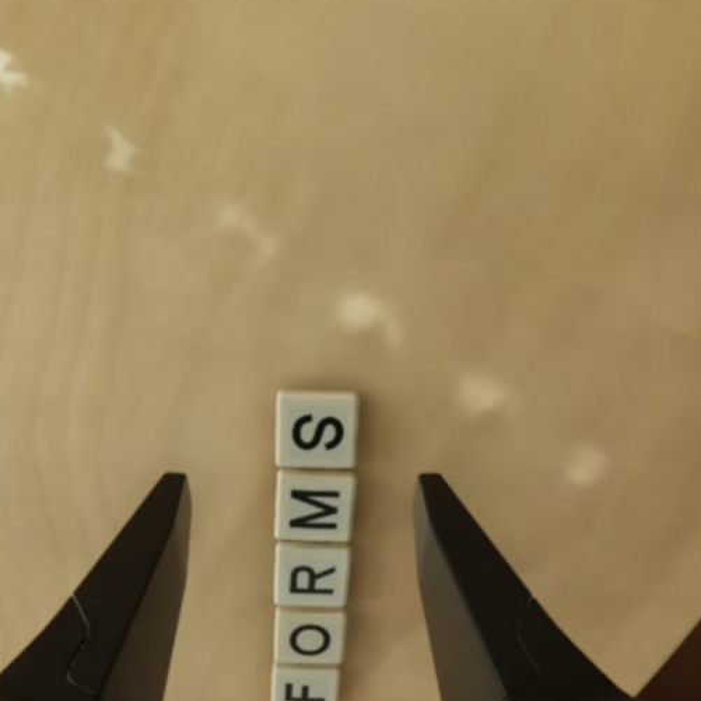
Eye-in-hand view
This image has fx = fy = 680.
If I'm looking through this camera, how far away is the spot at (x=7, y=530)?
about 16 centimetres
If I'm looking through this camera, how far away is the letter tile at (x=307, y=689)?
about 18 centimetres
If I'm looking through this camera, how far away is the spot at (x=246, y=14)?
about 13 centimetres
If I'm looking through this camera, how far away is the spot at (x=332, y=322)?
about 15 centimetres
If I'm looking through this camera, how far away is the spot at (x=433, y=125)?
about 14 centimetres
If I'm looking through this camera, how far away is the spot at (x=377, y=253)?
about 15 centimetres
